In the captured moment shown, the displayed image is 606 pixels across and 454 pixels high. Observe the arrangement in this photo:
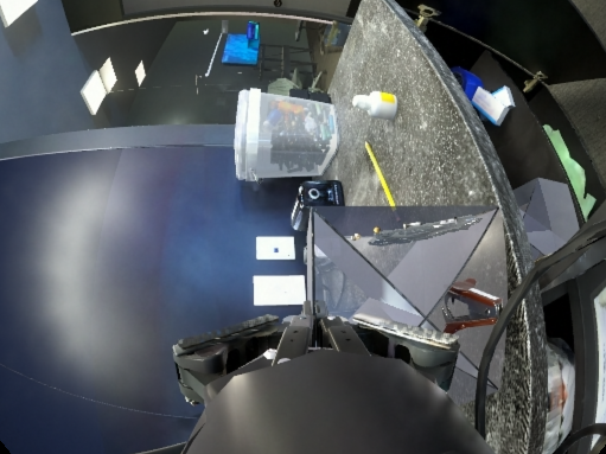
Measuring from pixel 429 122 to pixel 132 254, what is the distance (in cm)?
82.3

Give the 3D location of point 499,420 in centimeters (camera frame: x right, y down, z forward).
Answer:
(18.7, 19.1, 15.4)

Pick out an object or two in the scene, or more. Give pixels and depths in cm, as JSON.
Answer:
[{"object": "reddish-brown staple remover", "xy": [488, 311], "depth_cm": 15.7}, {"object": "white staple box", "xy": [498, 114], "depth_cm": 46.5}]

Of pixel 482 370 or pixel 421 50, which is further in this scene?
pixel 421 50

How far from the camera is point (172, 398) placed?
0.569 metres

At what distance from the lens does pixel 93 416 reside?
0.471m

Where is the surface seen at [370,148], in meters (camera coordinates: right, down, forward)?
(0.124, -0.142, 0.454)

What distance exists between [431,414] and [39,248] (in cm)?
111.3

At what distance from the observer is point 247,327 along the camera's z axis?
0.122m

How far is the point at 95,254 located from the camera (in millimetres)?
657

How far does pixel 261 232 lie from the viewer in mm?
800

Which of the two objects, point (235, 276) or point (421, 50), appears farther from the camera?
point (235, 276)

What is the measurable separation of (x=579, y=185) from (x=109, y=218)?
1.488 m

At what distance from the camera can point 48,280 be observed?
0.578m

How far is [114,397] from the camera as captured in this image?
52.0cm

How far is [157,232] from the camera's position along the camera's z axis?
0.730m

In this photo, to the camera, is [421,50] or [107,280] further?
[107,280]

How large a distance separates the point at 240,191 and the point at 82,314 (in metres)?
0.668
